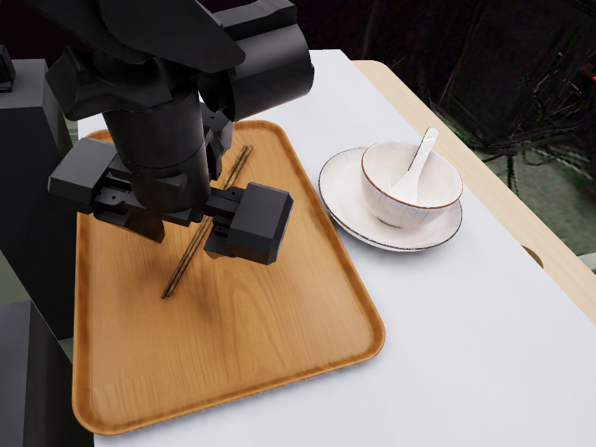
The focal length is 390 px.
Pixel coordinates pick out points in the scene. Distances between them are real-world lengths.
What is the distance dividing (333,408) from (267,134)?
14.94 inches

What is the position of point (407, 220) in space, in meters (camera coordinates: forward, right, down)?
(0.428, 0.119, -0.004)

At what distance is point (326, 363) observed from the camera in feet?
1.15

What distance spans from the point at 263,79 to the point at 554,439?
37.7 centimetres

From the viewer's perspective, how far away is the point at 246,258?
0.31 m

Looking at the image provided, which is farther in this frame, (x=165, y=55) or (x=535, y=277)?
(x=535, y=277)

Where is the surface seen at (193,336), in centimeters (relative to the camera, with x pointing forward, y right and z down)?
(34.9, -9.2, 10.0)

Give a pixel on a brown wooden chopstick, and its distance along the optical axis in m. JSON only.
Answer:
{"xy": [176, 279], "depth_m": 0.380}

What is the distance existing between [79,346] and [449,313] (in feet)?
1.13

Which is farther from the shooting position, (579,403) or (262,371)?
(579,403)

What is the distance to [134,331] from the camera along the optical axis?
34.5 centimetres

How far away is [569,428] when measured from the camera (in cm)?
34.6

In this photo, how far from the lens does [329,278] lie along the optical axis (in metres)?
0.41

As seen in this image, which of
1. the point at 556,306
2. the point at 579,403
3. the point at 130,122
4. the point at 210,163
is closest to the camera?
the point at 130,122

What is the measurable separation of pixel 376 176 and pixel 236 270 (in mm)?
217

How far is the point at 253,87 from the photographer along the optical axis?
239 mm

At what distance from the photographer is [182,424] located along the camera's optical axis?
0.30 meters

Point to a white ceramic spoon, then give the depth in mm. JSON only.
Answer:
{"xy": [402, 193], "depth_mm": 488}

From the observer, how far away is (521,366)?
38.0cm
